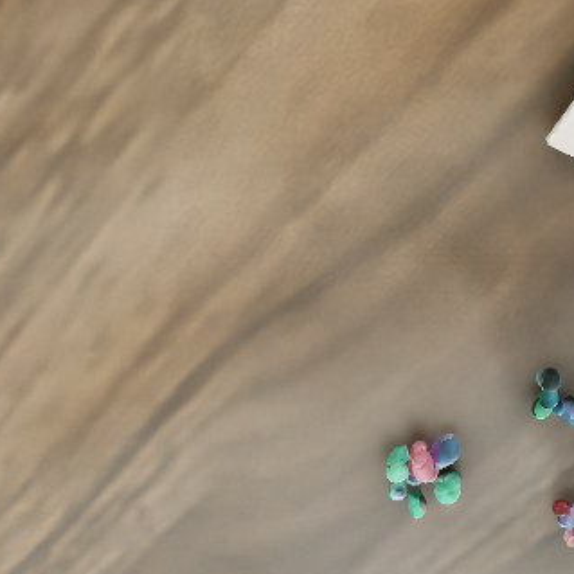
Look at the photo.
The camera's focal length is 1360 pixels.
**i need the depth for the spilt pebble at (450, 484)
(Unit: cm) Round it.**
29

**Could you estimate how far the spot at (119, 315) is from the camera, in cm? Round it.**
26

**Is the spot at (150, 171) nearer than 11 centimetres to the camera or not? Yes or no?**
no

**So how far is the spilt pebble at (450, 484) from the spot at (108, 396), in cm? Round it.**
7

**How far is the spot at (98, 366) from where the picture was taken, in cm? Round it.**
27

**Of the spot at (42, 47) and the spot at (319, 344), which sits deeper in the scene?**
spot at (319, 344)

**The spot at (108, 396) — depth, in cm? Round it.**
27

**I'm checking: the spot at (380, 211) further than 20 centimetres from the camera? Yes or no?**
yes

